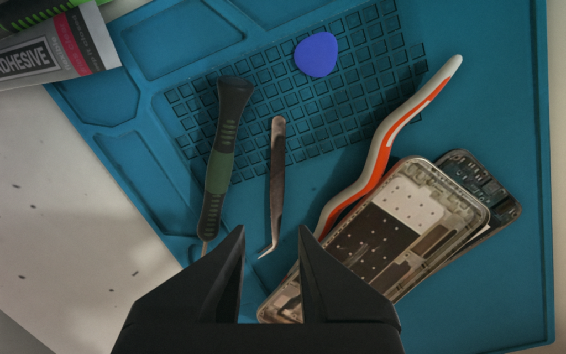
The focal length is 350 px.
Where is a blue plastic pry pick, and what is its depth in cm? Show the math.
Pixel: (323, 52)
Opposite edges: (315, 33), (315, 77)
Span in the image = 77 - 33 = 44 px
Real span: about 2.0 cm
Distance from the camera = focal length * real span / span in the image = 350 * 2.0 / 44 = 15.9 cm
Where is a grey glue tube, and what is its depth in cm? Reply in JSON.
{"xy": [24, 56], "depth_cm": 15.3}
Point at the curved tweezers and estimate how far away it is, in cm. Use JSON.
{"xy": [275, 159], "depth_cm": 19.1}
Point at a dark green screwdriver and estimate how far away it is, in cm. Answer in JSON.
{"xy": [229, 87], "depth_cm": 15.6}
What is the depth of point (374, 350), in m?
0.080
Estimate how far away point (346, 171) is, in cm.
19.7
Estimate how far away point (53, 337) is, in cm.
28.4
